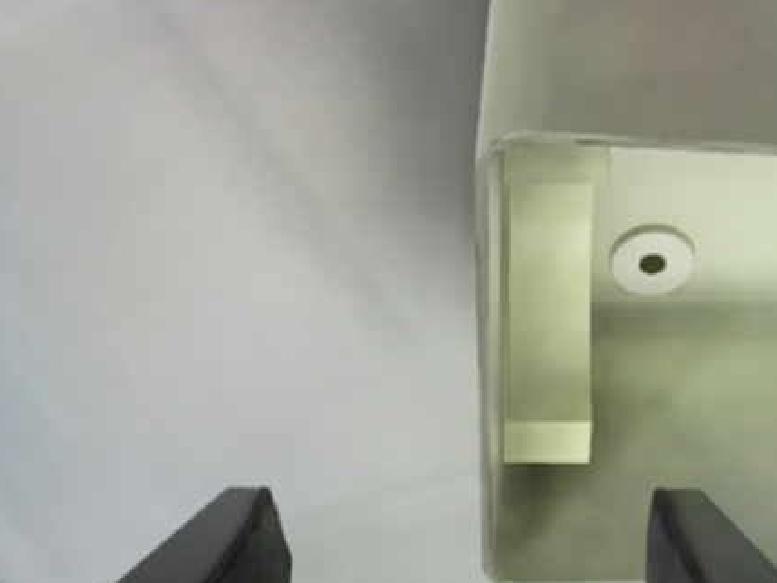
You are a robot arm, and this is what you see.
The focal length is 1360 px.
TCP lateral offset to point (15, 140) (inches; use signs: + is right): -3.1
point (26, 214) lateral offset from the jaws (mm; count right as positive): -82
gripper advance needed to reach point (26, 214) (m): 0.112
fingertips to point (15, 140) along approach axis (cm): 10.9
